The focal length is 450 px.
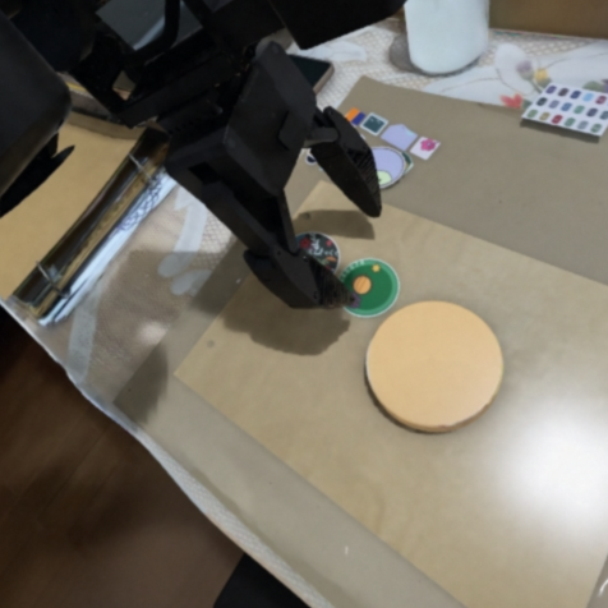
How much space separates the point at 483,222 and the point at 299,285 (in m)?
0.19

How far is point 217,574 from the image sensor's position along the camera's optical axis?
1.05 meters

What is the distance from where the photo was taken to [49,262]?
1.586 ft

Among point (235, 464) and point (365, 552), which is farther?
point (235, 464)

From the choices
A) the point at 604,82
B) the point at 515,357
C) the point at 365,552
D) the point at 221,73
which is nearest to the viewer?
the point at 221,73

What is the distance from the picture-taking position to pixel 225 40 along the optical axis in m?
0.18

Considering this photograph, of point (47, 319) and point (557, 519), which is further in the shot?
point (47, 319)

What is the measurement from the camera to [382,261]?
0.39 metres

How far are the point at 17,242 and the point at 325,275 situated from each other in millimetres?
385

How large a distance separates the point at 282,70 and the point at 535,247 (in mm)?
234

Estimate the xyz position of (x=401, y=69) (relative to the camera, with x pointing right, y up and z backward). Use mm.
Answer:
(106, 254, -487)

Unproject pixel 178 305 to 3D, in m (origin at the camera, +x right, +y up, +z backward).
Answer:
(-0.121, -0.002, -0.439)

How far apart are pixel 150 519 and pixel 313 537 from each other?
1.00 meters

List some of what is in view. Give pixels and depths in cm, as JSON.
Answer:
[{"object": "small lavender sticker", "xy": [396, 132], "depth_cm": 44.4}, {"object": "round green sticker", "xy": [383, 288], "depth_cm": 37.2}, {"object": "thick light orange disc", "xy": [418, 372], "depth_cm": 31.9}, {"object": "tablecloth", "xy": [178, 271], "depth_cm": 45.8}, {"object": "small label sticker sheet", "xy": [585, 109], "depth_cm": 38.8}]

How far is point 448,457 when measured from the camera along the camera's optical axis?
12.04 inches

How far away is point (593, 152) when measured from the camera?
37.3 centimetres

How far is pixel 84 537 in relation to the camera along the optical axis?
1184 mm

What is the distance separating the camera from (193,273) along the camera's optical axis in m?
0.45
